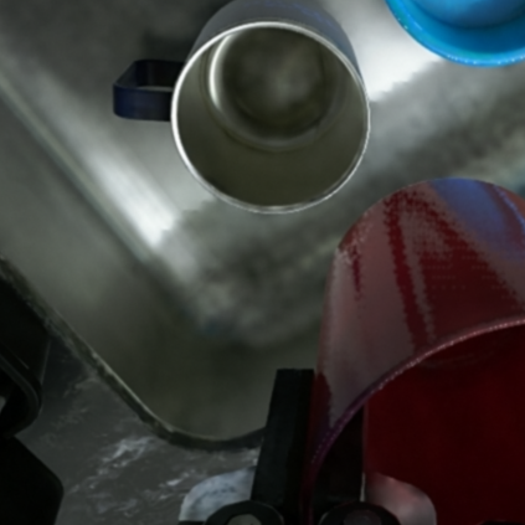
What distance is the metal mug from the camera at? 46.8 centimetres.
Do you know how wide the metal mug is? 9.0 centimetres.
